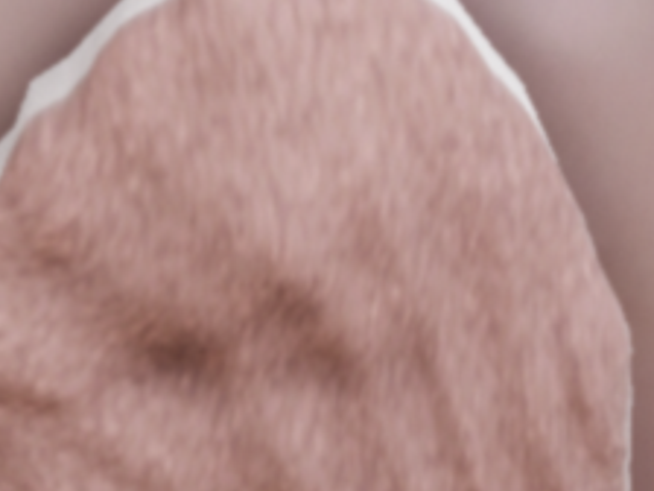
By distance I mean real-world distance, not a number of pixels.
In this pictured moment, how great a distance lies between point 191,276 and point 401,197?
0.96 inches

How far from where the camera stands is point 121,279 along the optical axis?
0.165 meters

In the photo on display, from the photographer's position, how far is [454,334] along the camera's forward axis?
0.555 ft

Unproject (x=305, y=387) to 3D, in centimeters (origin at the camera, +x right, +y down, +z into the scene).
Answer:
(-0.3, 1.6, 16.8)

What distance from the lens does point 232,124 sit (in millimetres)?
163

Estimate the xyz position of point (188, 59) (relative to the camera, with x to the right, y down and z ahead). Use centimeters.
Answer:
(-1.5, -2.1, 16.6)

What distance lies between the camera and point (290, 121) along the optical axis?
6.40 inches

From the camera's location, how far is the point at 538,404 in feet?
0.565

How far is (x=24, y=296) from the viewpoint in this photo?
0.169 m

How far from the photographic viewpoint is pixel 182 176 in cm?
16.3

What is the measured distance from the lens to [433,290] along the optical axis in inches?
6.60

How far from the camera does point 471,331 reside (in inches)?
6.70

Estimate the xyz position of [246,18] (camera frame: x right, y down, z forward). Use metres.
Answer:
(-0.009, -0.025, 0.165)

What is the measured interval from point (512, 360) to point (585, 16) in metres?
0.048
